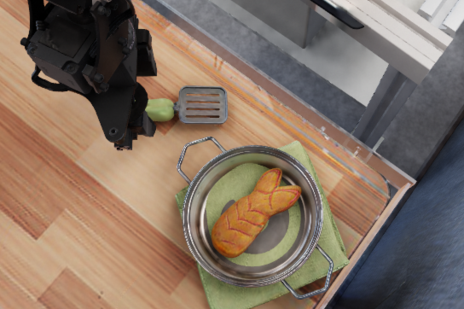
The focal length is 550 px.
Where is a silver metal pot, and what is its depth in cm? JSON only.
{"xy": [297, 177], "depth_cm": 42.3}
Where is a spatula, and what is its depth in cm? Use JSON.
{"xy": [155, 113], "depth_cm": 43.5}
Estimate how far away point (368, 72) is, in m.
0.878
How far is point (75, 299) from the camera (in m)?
0.401
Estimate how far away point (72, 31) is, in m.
0.285
